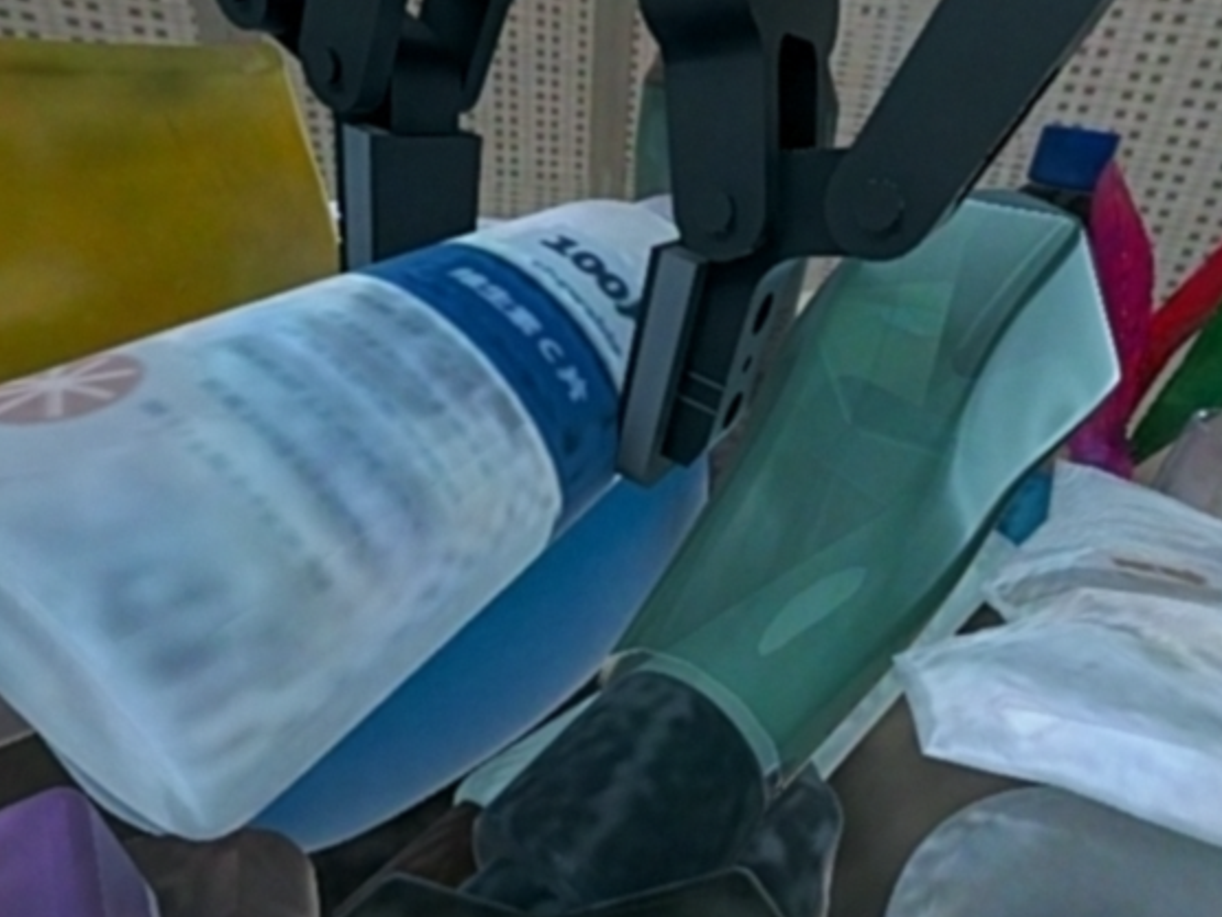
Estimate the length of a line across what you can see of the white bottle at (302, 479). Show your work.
Real span ≈ 4.5 cm
Edges: (246, 306), (376, 705)
Span in pixels = sqrt((376 - 246)^2 + (705 - 306)^2) = 420 px
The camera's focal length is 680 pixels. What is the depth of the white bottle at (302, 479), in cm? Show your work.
Distance = focal length * real span / span in pixels = 680 * 4.5 / 420 = 7.3 cm
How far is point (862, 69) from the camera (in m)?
0.87
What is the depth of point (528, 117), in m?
1.04
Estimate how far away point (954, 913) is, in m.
0.08
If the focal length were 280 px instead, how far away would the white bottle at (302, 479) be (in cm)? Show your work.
Distance = focal length * real span / span in pixels = 280 * 4.5 / 420 = 3.0 cm
